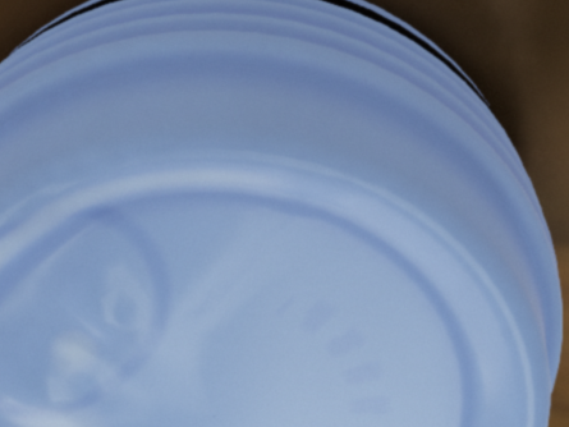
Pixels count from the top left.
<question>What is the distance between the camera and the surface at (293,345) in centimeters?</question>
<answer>10.2cm</answer>
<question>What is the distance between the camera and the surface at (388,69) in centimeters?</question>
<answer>10.0cm</answer>
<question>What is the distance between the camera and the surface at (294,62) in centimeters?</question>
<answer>9.5cm</answer>
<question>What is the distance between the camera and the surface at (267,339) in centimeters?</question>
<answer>10.1cm</answer>
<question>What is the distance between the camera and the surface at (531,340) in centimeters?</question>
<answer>9.8cm</answer>
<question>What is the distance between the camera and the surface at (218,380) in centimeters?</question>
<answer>10.4cm</answer>
